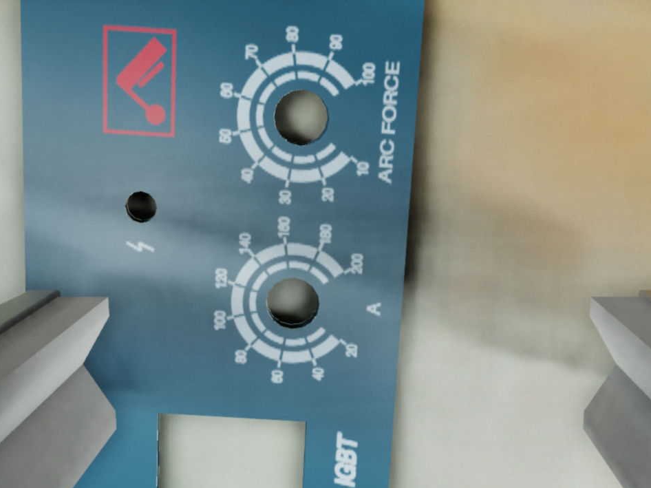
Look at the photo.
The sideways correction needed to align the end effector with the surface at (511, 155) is 1 inch to the right.
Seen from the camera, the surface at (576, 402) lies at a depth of 5 inches.
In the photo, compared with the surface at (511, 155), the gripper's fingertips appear lower.
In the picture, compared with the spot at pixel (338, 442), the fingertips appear higher.
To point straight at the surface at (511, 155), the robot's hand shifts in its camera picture up.
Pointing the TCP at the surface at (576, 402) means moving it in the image down.
